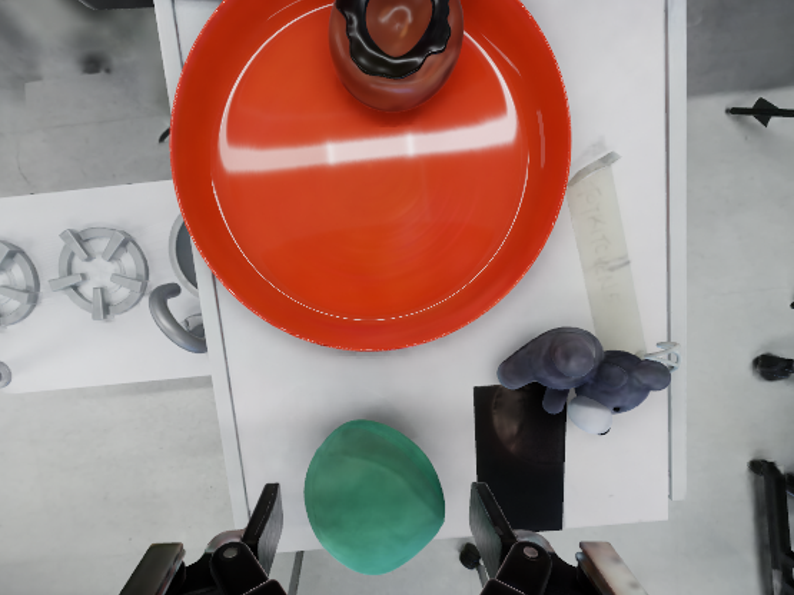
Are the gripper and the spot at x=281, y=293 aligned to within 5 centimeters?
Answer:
No.
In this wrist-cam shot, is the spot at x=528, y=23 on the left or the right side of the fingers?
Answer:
Going by the photo, right.
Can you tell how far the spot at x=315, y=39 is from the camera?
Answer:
Roughly 18.4 centimeters.
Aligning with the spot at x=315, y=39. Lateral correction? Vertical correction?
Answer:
2.9 centimeters left and 21.2 centimeters up should do it.
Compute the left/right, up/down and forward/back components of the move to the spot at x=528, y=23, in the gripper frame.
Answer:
In the end effector's frame, the offset from the fingertips to the spot at x=528, y=23 is 6.7 centimeters right, 20.9 centimeters up and 1.5 centimeters forward.
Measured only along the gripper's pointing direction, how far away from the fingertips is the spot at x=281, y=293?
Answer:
The spot at x=281, y=293: 3.1 centimeters.
